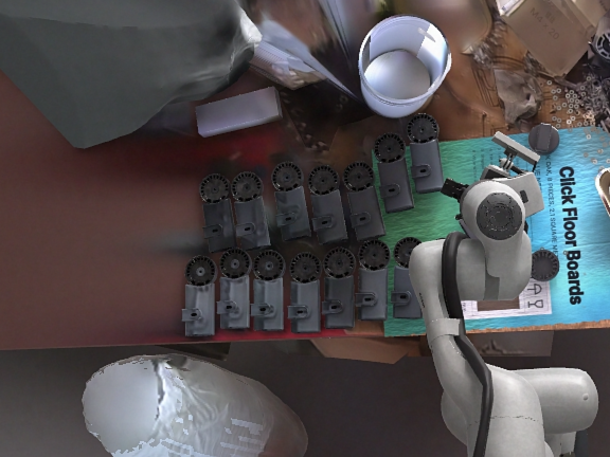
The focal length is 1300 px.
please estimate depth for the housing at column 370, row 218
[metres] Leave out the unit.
2.57
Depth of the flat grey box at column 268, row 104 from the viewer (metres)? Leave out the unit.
2.66
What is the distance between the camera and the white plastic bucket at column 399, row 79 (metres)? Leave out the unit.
2.65
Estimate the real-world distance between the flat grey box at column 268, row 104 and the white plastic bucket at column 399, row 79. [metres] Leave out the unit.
0.27
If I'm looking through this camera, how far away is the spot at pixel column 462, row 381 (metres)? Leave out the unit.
1.85
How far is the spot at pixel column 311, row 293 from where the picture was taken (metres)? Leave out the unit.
2.57
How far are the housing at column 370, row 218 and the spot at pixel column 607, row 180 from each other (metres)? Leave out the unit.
0.47
